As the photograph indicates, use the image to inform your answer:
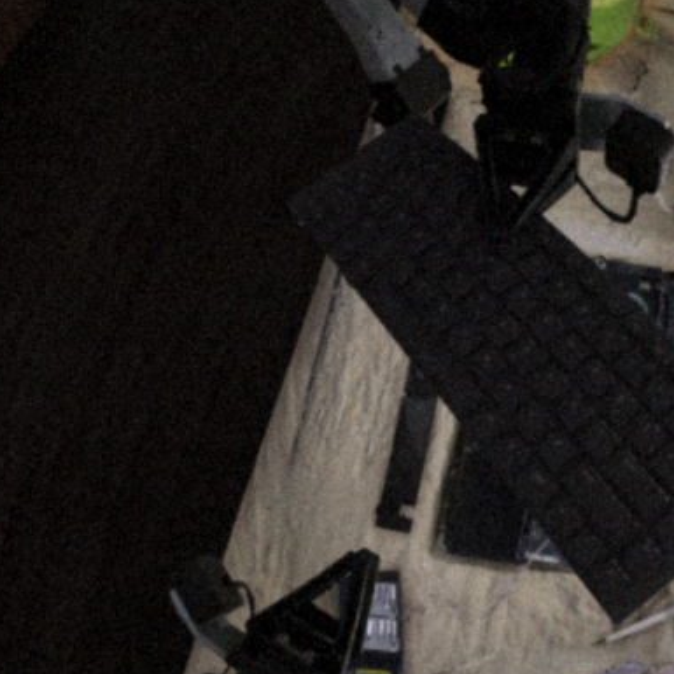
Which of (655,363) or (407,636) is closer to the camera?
(655,363)

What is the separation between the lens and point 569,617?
47.4 cm

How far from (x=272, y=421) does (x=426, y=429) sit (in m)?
0.179

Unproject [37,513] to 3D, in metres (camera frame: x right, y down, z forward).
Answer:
(-0.734, 0.447, 1.173)

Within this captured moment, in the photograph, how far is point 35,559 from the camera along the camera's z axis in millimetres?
1135

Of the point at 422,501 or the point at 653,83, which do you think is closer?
the point at 422,501

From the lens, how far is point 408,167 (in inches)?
14.32

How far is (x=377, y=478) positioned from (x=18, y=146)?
180.4 centimetres

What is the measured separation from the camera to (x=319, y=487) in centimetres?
57.8

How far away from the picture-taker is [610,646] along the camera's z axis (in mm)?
453

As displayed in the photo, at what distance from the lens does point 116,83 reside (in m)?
1.622

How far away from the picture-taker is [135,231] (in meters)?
1.370

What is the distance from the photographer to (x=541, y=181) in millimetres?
318

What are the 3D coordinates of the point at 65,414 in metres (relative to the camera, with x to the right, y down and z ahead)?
(-0.671, 0.199, 1.242)

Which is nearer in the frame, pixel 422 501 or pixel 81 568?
pixel 422 501

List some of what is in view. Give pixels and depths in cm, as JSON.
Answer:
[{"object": "black keyboard", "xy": [394, 228], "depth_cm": 34.6}, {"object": "black speaker cover strip", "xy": [412, 415], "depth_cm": 57.6}]

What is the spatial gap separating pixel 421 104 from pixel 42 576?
1.291m

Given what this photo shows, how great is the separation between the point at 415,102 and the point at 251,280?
2.467 ft
